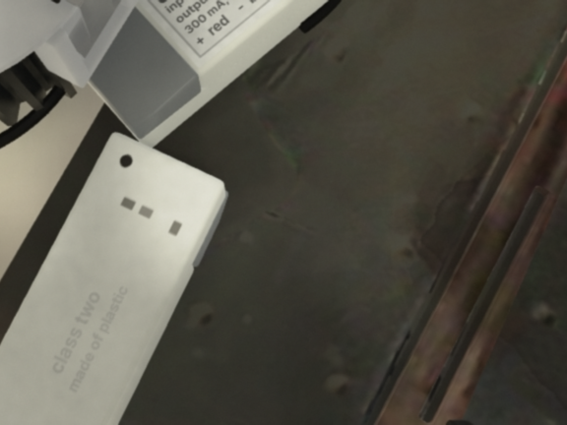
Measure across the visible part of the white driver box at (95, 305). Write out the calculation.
Real size ≈ 3.2 cm
Edge pixels: (37, 275), (159, 339)
Size in the image = √((159 − 37)² + (339 − 275)²) = 138 px
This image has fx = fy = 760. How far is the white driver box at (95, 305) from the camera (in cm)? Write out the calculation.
Distance from the camera = focal length × real size / size in the image = 760 × 3.2 / 138 = 17.6 cm
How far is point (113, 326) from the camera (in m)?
0.17
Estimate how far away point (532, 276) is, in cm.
19.6
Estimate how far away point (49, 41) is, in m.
0.15
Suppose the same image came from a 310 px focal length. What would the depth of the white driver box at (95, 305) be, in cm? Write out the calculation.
Distance from the camera = focal length × real size / size in the image = 310 × 3.2 / 138 = 7.2 cm
